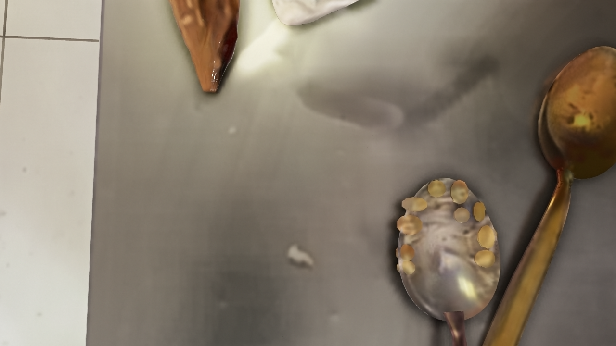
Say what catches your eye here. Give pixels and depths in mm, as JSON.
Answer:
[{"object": "gold spoon", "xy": [587, 136], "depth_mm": 278}, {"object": "steel spoon", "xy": [439, 227], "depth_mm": 263}]

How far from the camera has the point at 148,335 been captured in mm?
243

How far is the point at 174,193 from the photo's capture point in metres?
0.251

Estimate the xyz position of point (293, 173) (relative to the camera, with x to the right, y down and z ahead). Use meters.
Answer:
(-0.006, 0.000, 0.259)

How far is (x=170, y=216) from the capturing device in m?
0.250

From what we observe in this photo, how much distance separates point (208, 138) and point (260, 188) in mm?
33

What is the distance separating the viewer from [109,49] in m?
0.255

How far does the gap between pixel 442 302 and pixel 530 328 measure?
0.048 metres

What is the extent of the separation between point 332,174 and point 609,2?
170 mm

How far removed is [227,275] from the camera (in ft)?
0.821

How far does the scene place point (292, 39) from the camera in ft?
0.872

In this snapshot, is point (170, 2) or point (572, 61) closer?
point (170, 2)

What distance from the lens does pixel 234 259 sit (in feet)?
0.825

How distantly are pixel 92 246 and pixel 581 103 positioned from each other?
23.9cm

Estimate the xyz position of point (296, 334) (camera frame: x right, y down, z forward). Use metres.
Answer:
(-0.005, 0.071, 0.251)

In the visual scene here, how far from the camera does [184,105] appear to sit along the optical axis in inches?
10.08

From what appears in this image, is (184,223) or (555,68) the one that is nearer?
(184,223)
